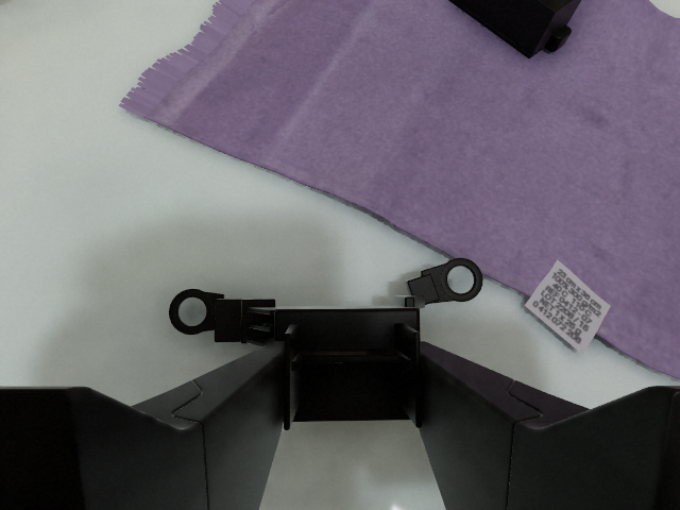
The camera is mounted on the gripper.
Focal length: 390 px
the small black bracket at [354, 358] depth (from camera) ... 98mm
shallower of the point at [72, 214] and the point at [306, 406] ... The point at [306, 406]
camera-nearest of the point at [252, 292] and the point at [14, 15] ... The point at [252, 292]
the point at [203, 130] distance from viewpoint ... 195mm
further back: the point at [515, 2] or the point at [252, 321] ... The point at [515, 2]
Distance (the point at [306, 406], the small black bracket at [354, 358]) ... 22mm
